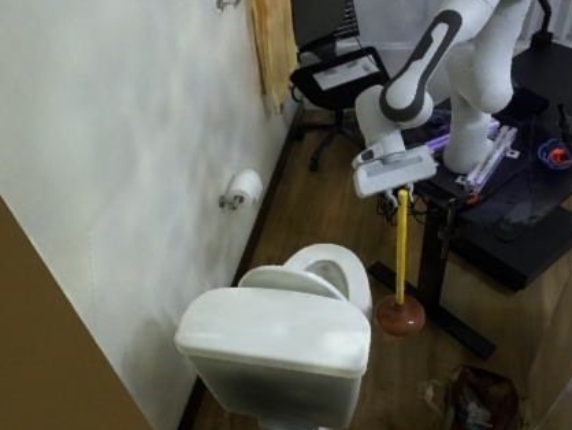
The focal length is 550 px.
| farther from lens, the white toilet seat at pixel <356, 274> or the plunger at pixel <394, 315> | The white toilet seat |
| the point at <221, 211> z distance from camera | 7.3 feet |
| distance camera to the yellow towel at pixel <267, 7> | 7.5 feet |
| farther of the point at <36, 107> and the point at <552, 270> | The point at <552, 270> |
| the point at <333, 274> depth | 6.8 feet |
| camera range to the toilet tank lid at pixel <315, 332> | 4.3 feet |
